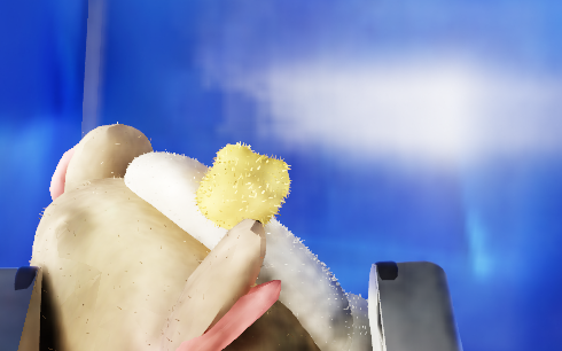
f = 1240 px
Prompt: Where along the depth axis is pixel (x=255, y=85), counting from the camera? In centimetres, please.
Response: Roughly 25.1 centimetres.

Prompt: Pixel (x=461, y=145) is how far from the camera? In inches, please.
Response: Roughly 9.7 inches.

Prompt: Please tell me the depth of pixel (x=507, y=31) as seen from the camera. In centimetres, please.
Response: Roughly 24.1 centimetres.

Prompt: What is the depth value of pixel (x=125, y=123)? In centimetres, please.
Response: Roughly 25.7 centimetres.

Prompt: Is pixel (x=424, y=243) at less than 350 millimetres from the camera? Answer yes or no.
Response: Yes.

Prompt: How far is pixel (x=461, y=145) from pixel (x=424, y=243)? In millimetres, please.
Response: Roughly 21 millimetres.

